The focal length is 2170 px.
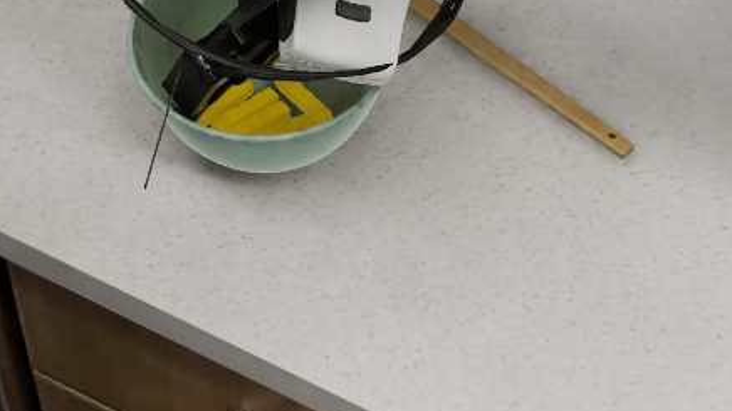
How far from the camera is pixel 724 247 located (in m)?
1.340

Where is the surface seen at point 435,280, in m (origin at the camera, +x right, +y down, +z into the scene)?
(0.043, 0.046, 1.325)

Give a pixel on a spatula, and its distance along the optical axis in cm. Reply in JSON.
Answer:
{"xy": [504, 64], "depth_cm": 142.2}

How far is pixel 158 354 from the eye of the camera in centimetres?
140.4

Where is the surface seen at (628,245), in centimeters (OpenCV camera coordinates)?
(16.3, 2.5, 134.1)

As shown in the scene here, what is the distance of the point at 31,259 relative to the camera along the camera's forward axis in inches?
53.35

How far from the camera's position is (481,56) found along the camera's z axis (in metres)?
1.428

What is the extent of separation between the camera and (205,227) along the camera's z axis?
1.351 metres

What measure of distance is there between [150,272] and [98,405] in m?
0.212

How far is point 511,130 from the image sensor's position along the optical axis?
1398mm

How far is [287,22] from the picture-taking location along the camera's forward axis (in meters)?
1.180

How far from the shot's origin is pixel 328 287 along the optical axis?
1322 millimetres
